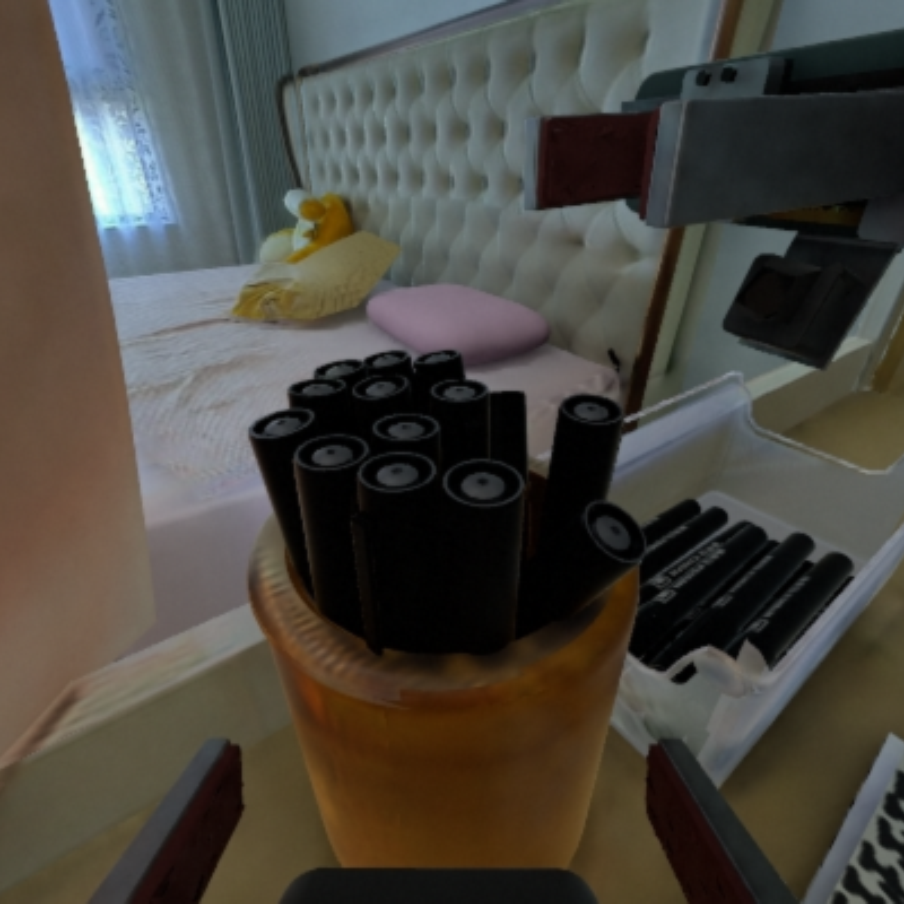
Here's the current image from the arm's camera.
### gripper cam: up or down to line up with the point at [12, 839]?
down

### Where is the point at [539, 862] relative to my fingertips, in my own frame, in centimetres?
right 2.4 centimeters; down 3.5 centimeters; forward 1.4 centimeters

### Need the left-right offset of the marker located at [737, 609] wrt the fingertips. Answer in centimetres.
right 12.4 centimeters

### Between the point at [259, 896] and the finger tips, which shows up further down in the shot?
the point at [259, 896]

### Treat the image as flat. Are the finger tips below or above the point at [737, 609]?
below

